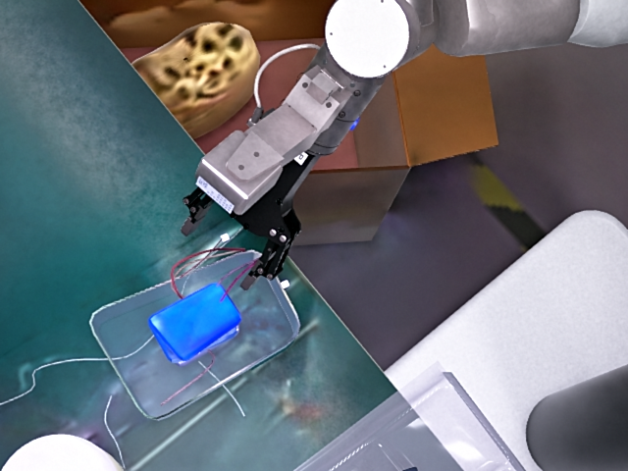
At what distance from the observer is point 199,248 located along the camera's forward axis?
107.0cm

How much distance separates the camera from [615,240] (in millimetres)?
1608

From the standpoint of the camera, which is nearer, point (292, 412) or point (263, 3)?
point (292, 412)

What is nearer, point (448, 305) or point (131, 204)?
point (131, 204)

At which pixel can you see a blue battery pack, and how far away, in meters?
(192, 315), 0.991 meters

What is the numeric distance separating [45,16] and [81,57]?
0.200ft

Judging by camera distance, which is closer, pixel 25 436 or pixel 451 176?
pixel 25 436

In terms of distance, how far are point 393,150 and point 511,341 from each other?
1.078ft

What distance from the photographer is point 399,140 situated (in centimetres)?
150.7

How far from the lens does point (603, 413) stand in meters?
1.210

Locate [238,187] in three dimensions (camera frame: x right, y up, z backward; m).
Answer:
(-0.053, 0.034, -0.756)

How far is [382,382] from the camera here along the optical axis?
105.0 centimetres

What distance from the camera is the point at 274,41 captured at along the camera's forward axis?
6.324ft

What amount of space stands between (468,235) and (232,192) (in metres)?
1.158

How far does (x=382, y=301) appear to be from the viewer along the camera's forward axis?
1823 mm

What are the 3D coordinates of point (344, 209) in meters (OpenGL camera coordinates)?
(0.048, 0.040, -1.641)

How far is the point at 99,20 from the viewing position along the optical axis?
5.857ft

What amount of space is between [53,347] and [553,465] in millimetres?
740
